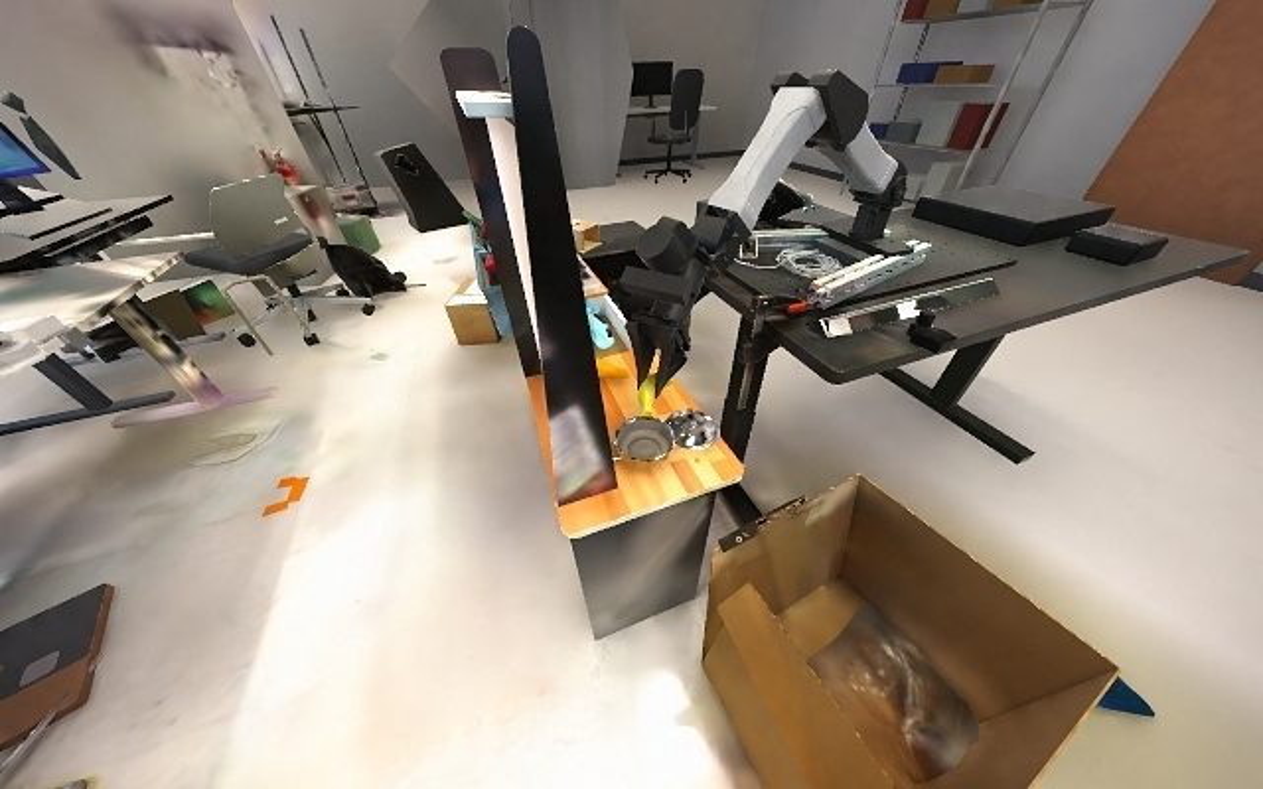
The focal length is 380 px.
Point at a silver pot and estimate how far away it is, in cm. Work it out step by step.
Pixel: (646, 432)
Edges: (616, 435), (672, 448)
Size in the image = √((672 - 616)² + (448 - 435)²) = 57 px
Real size ≈ 9.8 cm
Depth = focal length × real size / size in the image = 380 × 9.8 / 57 = 65.3 cm
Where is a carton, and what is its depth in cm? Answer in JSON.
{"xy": [808, 618], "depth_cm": 94.2}
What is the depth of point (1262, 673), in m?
0.84
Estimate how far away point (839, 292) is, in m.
0.70
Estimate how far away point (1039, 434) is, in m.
1.39
